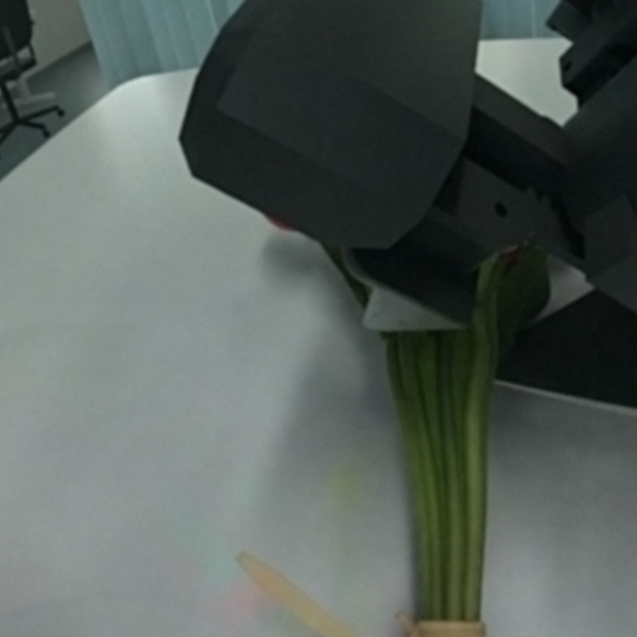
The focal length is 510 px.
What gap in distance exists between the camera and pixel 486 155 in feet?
0.295

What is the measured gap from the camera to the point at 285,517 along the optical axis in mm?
169

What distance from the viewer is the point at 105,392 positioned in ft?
0.724

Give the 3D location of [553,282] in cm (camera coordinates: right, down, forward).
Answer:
(10.7, -1.2, 21.9)

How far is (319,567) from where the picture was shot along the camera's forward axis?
0.506 ft

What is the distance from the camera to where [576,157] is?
0.084 m

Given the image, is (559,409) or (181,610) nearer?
(181,610)

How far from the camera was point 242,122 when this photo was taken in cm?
6.5

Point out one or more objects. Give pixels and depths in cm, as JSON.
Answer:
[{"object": "red flowers", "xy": [436, 427], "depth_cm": 14.1}]

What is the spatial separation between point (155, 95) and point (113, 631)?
0.527 m

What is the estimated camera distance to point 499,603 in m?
0.134

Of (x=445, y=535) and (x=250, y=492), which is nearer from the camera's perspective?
(x=445, y=535)

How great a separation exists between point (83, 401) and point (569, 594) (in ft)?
0.670

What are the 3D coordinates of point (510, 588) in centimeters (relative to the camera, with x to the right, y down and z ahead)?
(5.6, 8.5, 13.6)

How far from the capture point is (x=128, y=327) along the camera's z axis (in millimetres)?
250

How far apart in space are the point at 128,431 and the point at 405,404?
0.119 meters

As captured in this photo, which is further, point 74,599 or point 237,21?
point 74,599
